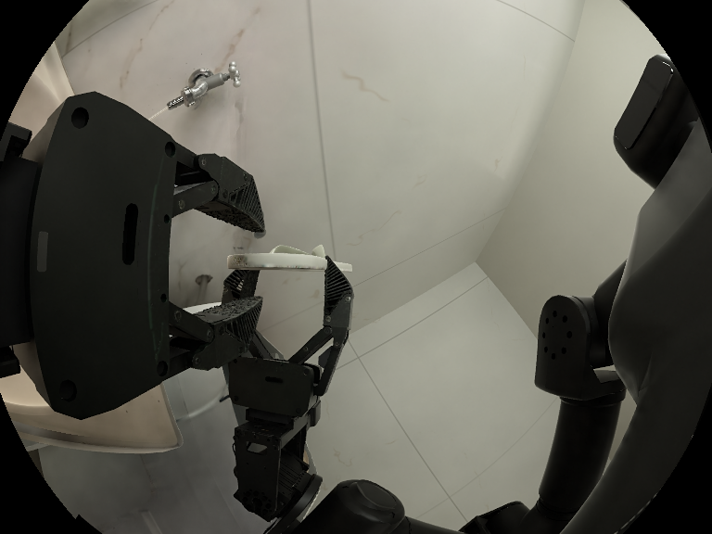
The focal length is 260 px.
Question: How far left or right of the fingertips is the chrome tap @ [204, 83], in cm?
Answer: Left by 16.4 centimeters

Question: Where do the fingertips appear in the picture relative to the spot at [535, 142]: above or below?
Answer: Below

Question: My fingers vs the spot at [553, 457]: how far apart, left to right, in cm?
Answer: Right by 31.3 centimeters

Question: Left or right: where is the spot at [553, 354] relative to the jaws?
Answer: Right

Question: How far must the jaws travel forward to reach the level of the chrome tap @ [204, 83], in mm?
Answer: 74 millimeters

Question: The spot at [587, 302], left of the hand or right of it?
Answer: Right

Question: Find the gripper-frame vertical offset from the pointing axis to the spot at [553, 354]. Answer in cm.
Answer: Down by 9.7 centimeters

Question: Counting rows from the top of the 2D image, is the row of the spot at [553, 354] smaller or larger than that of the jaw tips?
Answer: Larger

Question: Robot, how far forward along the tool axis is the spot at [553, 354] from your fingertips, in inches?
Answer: 1.4 inches

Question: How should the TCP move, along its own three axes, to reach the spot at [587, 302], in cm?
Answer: Right by 31.7 centimeters; down by 3.9 centimeters; forward by 1.7 centimeters

